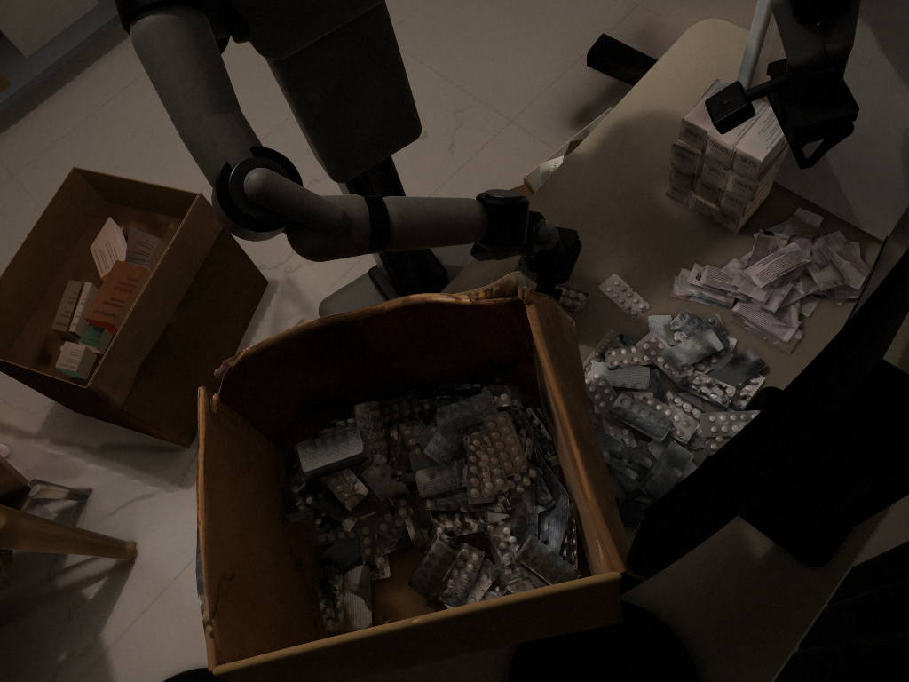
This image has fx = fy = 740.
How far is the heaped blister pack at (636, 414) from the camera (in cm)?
97.0
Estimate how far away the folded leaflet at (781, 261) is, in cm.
106.6
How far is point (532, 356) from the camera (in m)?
0.898
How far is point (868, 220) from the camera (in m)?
1.040
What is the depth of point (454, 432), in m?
0.931
